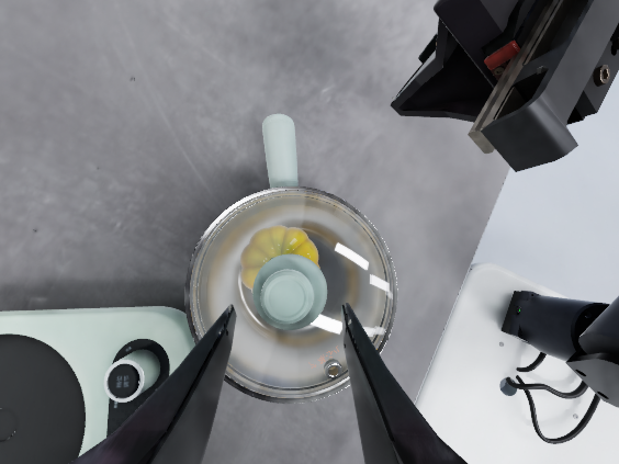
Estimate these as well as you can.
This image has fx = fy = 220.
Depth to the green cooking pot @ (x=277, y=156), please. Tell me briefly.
From where the picture was taken, the green cooking pot @ (x=277, y=156) is about 200 mm away.

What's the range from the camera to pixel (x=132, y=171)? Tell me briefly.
Along the camera's viewing axis, pixel (x=132, y=171) is 271 mm out.

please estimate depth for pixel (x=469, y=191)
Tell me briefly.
Pixel (x=469, y=191) appears at a camera distance of 275 mm.

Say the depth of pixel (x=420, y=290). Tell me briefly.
The distance from the camera to pixel (x=420, y=290) is 258 mm.

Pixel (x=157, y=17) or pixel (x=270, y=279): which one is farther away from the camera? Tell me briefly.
As for pixel (x=157, y=17) and pixel (x=270, y=279), the farther away is pixel (x=157, y=17).

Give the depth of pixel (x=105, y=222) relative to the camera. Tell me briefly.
The distance between the lens and pixel (x=105, y=222) is 262 mm.

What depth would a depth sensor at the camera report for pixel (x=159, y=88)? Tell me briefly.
Pixel (x=159, y=88) is at a depth of 287 mm.

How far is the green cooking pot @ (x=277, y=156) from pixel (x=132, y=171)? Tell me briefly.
The straight-line distance between the green cooking pot @ (x=277, y=156) and pixel (x=132, y=171) is 205 mm.

